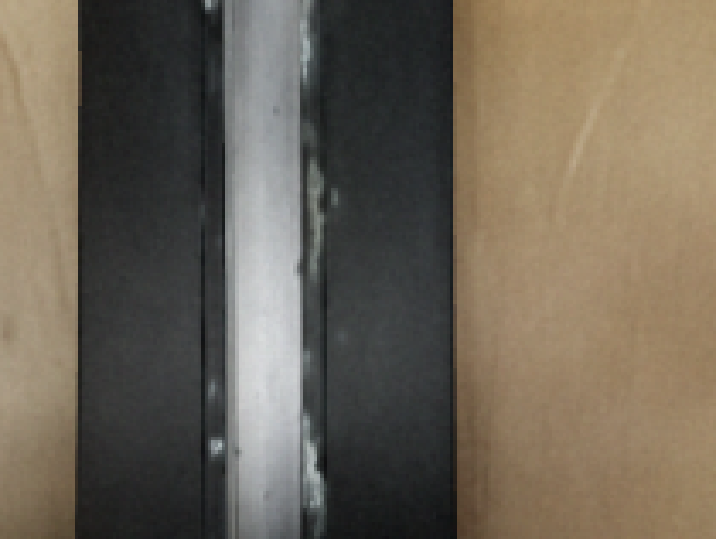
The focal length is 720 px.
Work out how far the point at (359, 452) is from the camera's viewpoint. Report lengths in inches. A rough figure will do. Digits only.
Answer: 5
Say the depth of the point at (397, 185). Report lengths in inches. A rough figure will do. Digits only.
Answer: 5
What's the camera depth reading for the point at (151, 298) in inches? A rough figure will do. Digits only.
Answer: 5
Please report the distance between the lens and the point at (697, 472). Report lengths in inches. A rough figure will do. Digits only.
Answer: 6
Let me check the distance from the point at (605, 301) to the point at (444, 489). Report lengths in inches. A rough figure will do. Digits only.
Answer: 2
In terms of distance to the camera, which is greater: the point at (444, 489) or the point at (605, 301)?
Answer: point at (605, 301)
